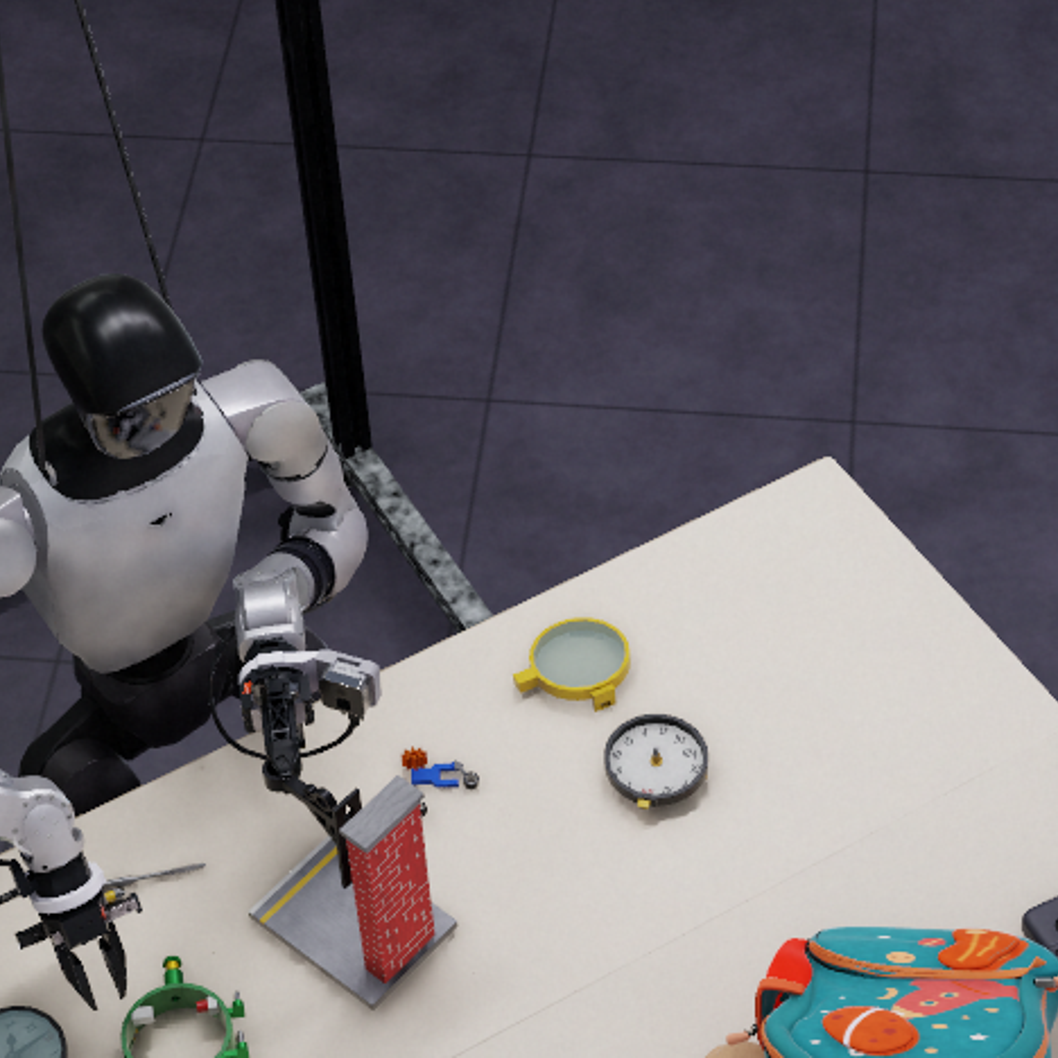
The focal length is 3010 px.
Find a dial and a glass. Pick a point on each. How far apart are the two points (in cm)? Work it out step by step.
Dial: pixel (636, 753), depth ≈ 278.8 cm
Glass: pixel (566, 647), depth ≈ 287.5 cm
Gap in the image plane ≈ 10.8 cm
Depth gap = 287.5 − 278.8 = 8.7 cm
Distance = √(gap in the image plane² + depth gap²) = √(10.8² + 8.7²) = 13.9 cm
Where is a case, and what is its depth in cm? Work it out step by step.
Location: (177, 993)
Opposite edges: (131, 1007), (243, 1007)
Size in pixels = 243 − 131 = 112 px
Physical size ≈ 9.9 cm
Distance = focal length × physical size / size in pixels = 3010 × 9.9 / 112 = 266.1 cm
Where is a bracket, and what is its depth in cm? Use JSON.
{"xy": [322, 810], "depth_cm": 256.5}
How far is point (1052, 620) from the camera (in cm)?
385.6
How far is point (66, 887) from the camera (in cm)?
251.5
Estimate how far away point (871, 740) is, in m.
2.800
